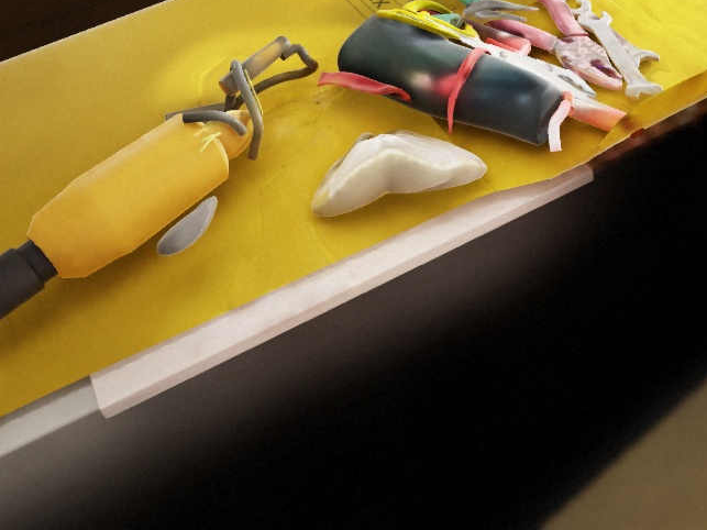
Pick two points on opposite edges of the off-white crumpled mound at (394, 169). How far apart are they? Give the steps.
Real size ≈ 5.0 cm
Edge pixels: (385, 133), (400, 193)
Size in pixels = √((400 − 385)² + (193 − 133)²) = 62 px
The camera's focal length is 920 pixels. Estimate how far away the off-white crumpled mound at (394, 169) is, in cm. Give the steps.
Depth = focal length × real size ÷ size in pixels = 920 × 5.0 ÷ 62 = 74.2 cm
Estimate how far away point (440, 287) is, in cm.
76.5
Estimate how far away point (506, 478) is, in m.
1.012
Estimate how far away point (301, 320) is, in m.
0.700
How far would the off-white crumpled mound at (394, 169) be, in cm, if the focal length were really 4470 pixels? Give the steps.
Depth = focal length × real size ÷ size in pixels = 4470 × 5.0 ÷ 62 = 360.5 cm
